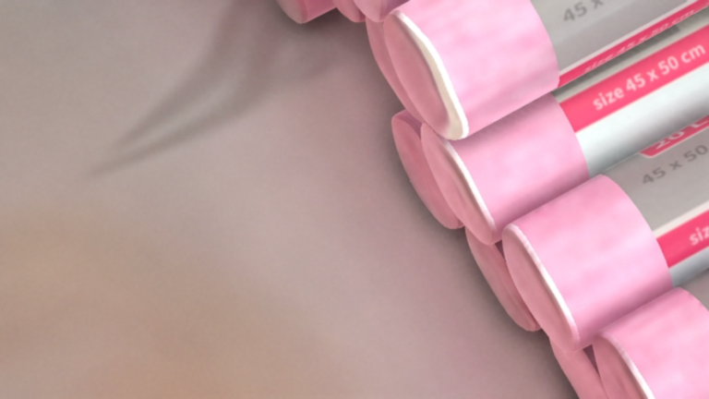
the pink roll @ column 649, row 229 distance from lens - 34.8 cm
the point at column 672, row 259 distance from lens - 34.9 cm
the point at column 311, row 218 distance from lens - 40.7 cm
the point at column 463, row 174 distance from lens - 35.5 cm
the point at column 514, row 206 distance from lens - 35.9 cm
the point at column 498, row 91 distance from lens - 34.3 cm
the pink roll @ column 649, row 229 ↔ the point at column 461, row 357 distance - 6.2 cm
